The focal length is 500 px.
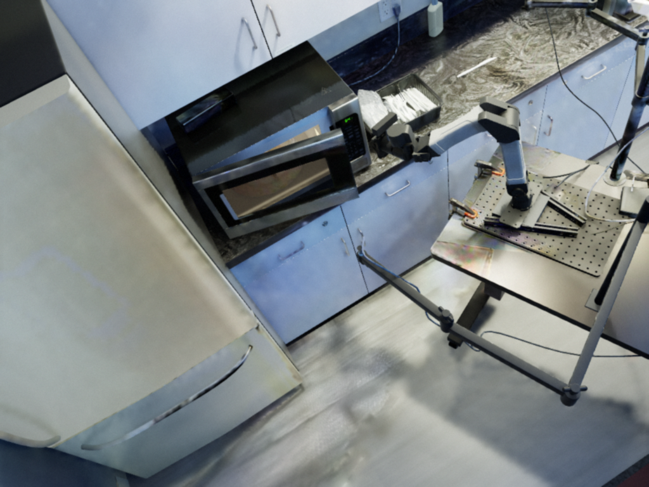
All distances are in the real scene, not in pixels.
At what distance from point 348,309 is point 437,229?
1.939 ft

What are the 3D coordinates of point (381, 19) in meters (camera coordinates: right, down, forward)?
(0.243, -0.955, 2.146)

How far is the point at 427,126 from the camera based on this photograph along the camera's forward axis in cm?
196.6

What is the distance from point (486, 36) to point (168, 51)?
4.571 ft

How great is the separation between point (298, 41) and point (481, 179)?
810 millimetres

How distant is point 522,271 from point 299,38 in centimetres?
105.1

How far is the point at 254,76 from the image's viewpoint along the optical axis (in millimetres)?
1816

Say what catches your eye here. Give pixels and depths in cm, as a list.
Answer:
- counter door [288,307]: 224.5 cm
- soap bottle [435,15]: 216.5 cm
- dark elongated box [195,119]: 169.4 cm
- black tray [424,87]: 199.1 cm

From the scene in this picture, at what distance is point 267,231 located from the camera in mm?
1857

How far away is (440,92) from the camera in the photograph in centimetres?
205.1

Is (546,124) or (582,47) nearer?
(582,47)

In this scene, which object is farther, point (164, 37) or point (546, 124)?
point (546, 124)

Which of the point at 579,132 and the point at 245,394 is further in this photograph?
the point at 579,132

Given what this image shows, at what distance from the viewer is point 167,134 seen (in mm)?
2044

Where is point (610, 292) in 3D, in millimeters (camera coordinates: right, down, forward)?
(611, 104, 1073)

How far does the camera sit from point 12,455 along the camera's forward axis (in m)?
1.690

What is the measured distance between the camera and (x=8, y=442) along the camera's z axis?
1.707m

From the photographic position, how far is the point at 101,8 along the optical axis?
132.6cm
